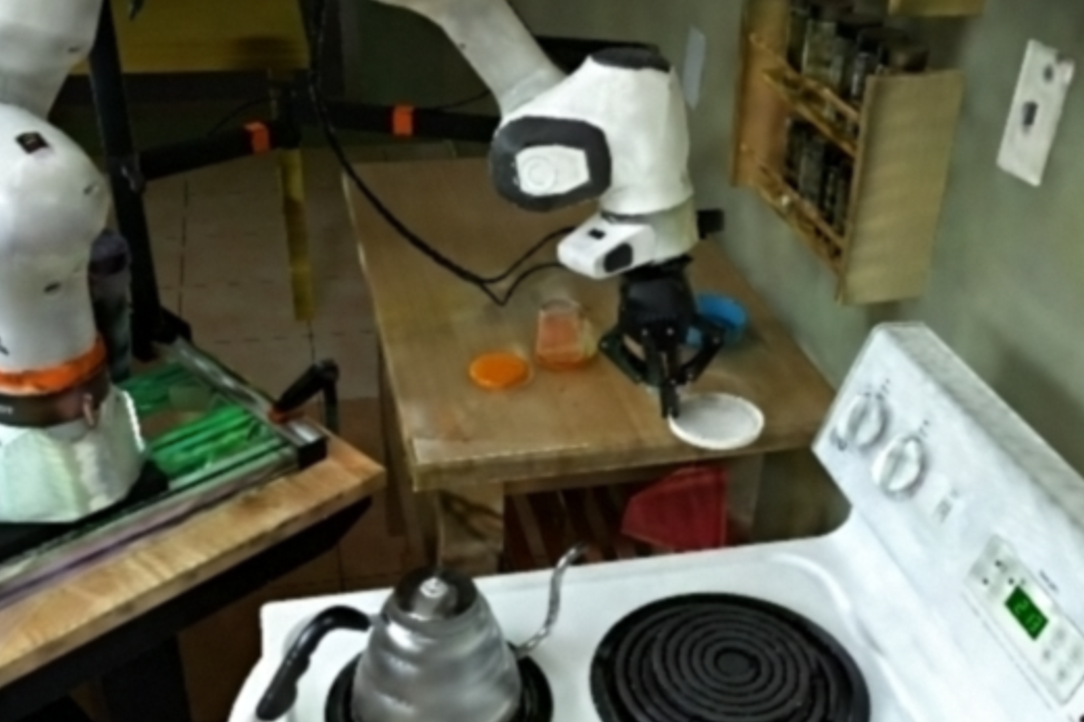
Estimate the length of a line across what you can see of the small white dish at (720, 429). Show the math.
True size: about 9.5 cm
Edges: (669, 421), (763, 421)
Size in the image = 763 - 669 = 94 px
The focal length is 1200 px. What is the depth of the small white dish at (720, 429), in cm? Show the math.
Distance from the camera = focal length * true size / size in the image = 1200 * 9.5 / 94 = 121.3 cm
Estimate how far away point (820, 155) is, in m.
1.345
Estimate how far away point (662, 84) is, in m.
1.020
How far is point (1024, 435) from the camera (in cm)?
94.8
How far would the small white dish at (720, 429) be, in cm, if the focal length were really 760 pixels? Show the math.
Distance from the camera = focal length * true size / size in the image = 760 * 9.5 / 94 = 76.8 cm
